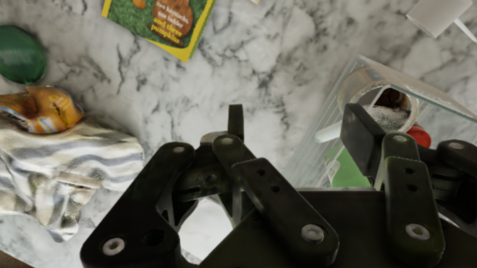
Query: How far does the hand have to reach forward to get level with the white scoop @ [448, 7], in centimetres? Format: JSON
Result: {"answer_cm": 21.9}
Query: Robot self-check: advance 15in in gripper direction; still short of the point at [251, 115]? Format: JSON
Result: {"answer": false}
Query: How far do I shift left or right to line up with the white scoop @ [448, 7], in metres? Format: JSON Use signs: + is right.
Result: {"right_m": 0.207}
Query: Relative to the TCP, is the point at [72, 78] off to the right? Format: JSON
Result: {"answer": false}
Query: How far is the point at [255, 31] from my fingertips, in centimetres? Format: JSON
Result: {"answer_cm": 28.1}
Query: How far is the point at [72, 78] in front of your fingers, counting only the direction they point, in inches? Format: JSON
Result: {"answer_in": 12.0}
